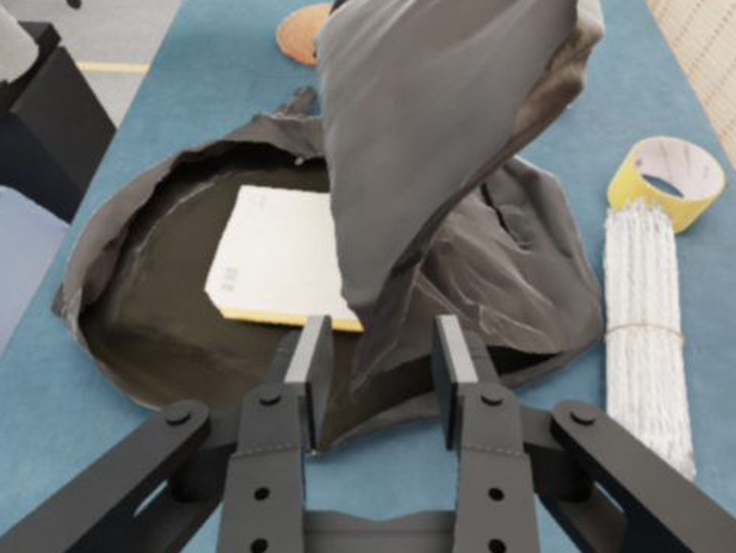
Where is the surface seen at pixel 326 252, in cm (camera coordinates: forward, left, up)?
(40.6, 3.8, 2.2)

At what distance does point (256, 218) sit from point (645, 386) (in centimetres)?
35.1

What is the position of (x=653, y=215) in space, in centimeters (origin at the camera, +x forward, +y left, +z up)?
(37.2, -24.9, 5.3)

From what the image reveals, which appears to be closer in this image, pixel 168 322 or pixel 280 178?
pixel 168 322

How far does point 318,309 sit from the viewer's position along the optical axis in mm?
374

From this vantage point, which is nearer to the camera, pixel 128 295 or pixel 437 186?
pixel 437 186

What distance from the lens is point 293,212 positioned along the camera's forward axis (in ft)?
1.40

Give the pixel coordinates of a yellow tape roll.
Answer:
(698, 178)

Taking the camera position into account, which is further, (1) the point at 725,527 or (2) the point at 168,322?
(2) the point at 168,322

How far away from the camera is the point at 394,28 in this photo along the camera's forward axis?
22.7 cm

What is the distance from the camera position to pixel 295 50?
0.59 m

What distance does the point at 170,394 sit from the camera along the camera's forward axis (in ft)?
1.13

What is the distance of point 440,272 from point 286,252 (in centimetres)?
17.3

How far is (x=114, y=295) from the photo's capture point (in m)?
0.38

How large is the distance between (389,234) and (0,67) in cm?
60.8

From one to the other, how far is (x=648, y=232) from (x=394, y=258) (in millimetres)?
295

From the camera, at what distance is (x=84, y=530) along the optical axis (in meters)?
0.07

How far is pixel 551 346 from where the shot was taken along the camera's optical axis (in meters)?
0.32
